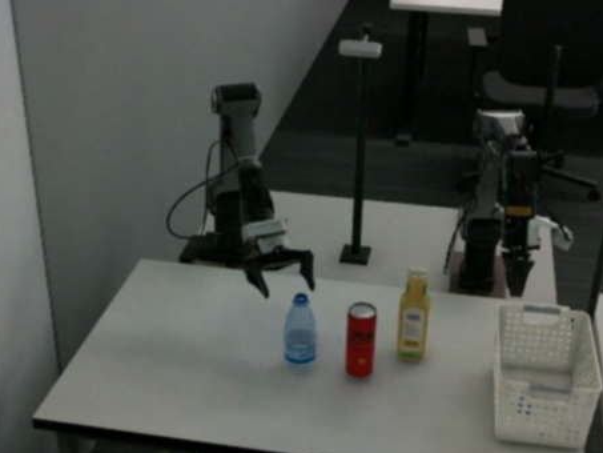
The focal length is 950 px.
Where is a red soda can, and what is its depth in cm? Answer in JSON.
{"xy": [357, 363], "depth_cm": 184.5}
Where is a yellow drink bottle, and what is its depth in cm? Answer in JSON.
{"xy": [417, 347], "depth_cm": 190.6}
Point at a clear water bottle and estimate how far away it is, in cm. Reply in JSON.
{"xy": [298, 361], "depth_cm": 187.0}
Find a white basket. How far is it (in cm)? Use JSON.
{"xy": [541, 389], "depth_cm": 163.4}
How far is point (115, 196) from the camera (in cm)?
274.0
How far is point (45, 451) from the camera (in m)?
2.21
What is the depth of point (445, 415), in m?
1.78
